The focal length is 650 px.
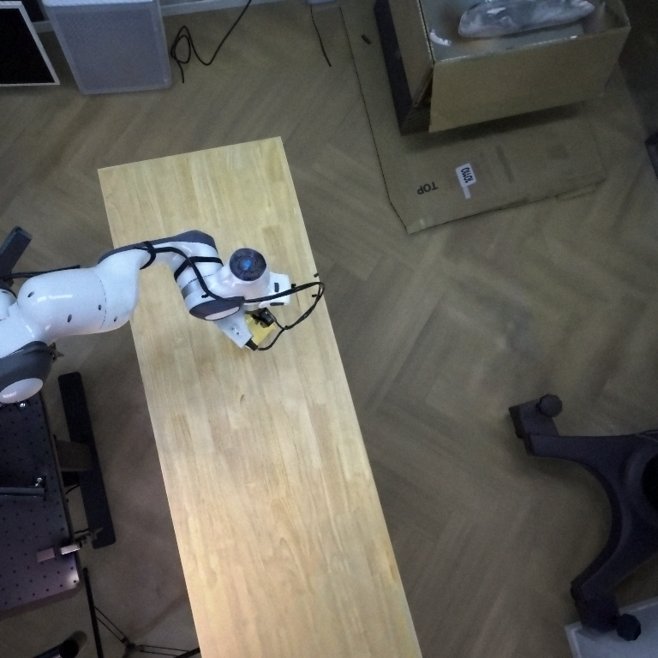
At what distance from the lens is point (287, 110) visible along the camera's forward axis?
2635 millimetres

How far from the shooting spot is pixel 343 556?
1.633 metres

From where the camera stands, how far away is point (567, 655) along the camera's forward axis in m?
2.321

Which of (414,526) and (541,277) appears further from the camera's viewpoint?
(541,277)

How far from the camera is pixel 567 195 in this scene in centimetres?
269.4

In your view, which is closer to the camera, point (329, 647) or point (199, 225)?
point (329, 647)

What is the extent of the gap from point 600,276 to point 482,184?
605 millimetres

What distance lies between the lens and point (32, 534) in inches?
58.58

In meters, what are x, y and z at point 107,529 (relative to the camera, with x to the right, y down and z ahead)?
(-0.745, 0.675, 2.191)

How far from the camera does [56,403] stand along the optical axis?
2.288 meters

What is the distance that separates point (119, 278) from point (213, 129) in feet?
5.397

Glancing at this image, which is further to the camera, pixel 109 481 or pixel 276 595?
pixel 109 481

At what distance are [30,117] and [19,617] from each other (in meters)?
1.794

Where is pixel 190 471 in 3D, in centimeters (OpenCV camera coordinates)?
(-34.6, 35.7, 163.0)

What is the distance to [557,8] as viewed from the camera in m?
2.297

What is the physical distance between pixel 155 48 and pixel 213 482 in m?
1.587

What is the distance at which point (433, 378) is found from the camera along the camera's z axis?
2.474 meters
